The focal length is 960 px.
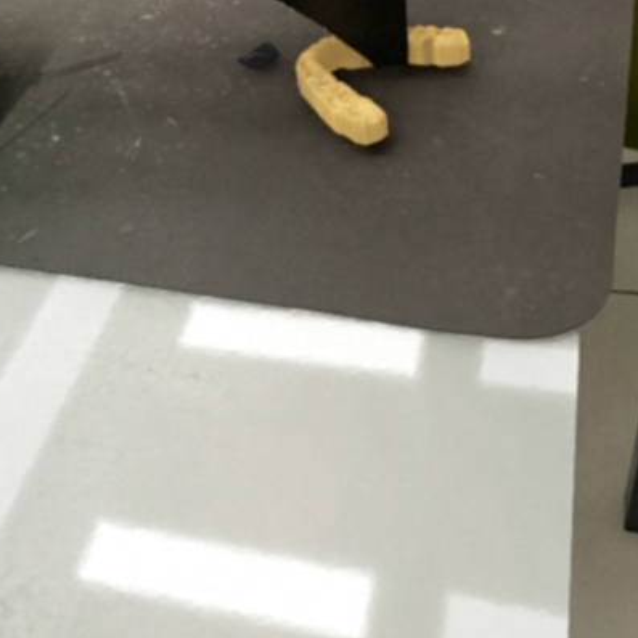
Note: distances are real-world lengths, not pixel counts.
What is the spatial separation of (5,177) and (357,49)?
5.81 inches

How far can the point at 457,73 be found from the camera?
15.07 inches

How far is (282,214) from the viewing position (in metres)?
0.34

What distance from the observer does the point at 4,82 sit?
0.41 metres

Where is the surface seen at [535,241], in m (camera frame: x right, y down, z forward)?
(0.069, -0.025, 0.315)

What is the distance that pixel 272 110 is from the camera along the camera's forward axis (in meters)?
0.38

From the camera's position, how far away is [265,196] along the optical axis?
1.126 ft

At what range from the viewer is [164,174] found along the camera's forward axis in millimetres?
358

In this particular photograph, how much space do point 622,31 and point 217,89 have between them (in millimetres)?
165

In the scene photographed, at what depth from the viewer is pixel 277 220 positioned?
1.095 feet

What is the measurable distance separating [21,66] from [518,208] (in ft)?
0.78

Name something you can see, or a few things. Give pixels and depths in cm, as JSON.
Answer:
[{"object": "yellow dental arch model", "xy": [360, 127], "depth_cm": 34.2}]

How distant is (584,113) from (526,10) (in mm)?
77

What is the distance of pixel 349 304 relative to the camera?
304mm

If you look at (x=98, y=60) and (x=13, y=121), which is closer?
(x=13, y=121)

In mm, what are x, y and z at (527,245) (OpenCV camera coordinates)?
(66, -24, 314)

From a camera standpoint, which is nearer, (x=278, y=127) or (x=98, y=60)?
(x=278, y=127)

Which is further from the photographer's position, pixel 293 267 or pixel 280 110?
pixel 280 110
